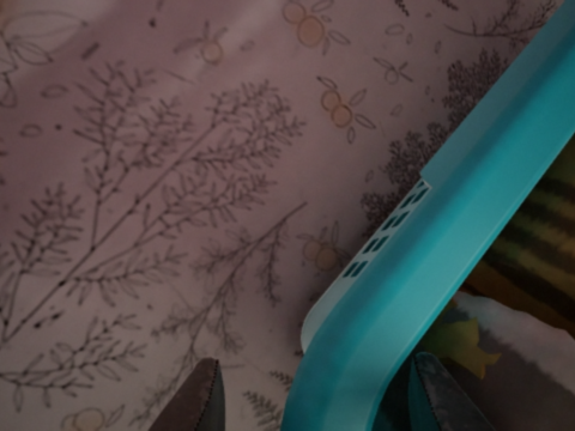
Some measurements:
What's the distance to the blue plastic basket seen at x=496, y=133 from the camera position?
Answer:
Depth: 0.094 metres.
Tell me which of the point at x=334, y=325 and the point at x=389, y=146 sits nearer to the lens.
Answer:
Should be the point at x=334, y=325.
How far from the camera would you say the point at x=167, y=212 is?
Answer:
Somewhere near 0.171 metres.
The point at x=112, y=26 is how far from the camera?
Answer:
It's about 0.165 metres away.
